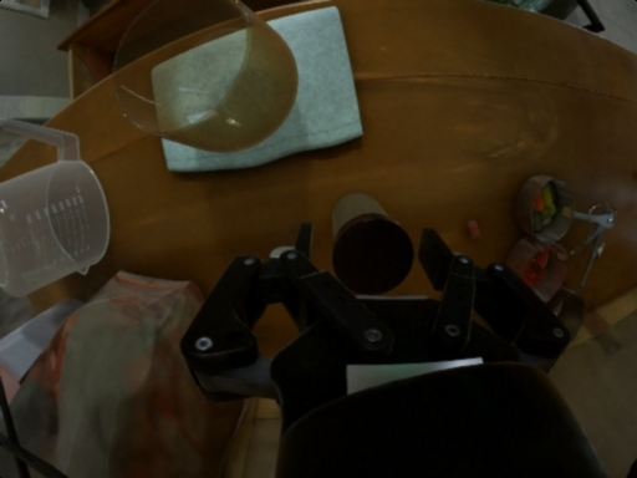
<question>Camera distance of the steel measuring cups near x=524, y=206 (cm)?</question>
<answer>approx. 19.9 centimeters</answer>
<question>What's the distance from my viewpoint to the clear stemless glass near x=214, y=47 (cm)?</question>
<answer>approx. 15.1 centimeters</answer>
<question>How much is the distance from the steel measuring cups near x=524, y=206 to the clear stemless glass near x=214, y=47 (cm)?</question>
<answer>approx. 28.5 centimeters</answer>
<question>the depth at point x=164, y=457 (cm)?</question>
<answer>approx. 12.3 centimeters</answer>
